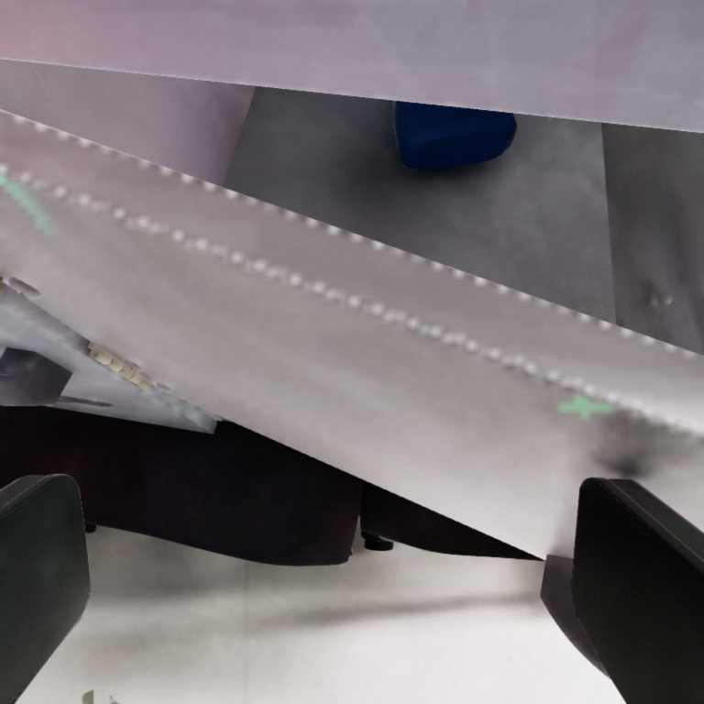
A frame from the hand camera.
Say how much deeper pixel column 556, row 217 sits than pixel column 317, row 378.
18.1 centimeters
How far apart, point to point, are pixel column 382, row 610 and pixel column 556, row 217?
70.0 centimeters
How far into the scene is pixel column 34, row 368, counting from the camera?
18.4 centimeters
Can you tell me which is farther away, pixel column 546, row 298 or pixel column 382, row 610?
Pixel column 382, row 610
